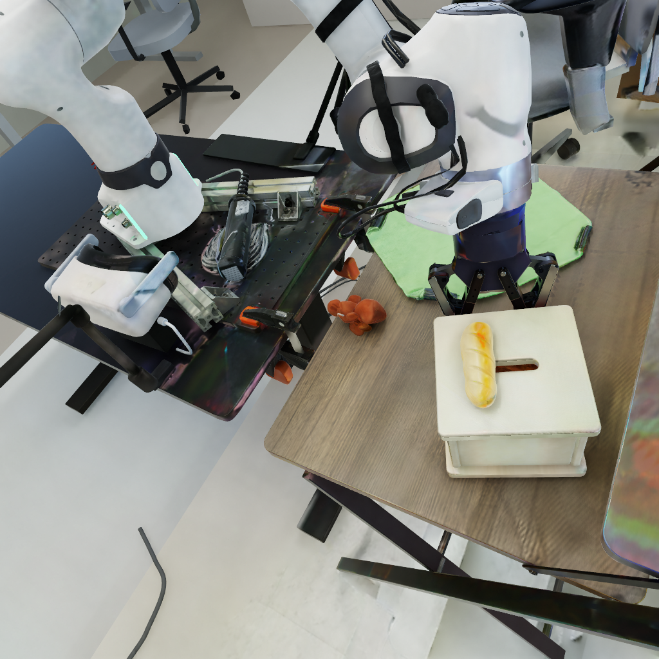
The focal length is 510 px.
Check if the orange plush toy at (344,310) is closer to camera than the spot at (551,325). No.
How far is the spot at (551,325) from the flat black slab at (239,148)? 84.7 centimetres.
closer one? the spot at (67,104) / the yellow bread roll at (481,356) The yellow bread roll at (481,356).
